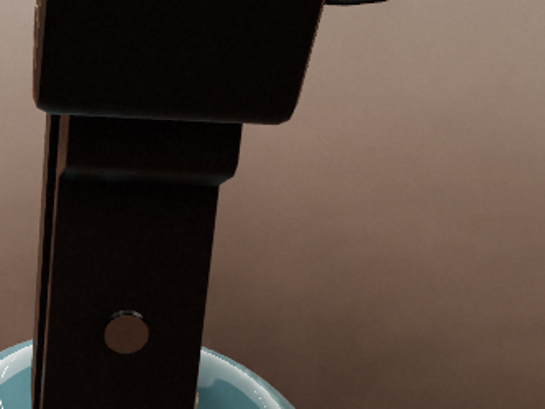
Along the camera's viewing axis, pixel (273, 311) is 355 millimeters out.
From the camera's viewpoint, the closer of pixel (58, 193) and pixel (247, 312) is pixel (58, 193).
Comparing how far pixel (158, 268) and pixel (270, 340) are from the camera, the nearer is pixel (158, 268).
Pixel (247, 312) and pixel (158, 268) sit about 127 millimeters from each other.
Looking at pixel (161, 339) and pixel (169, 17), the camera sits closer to pixel (169, 17).
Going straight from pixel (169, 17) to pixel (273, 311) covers 181 millimeters.
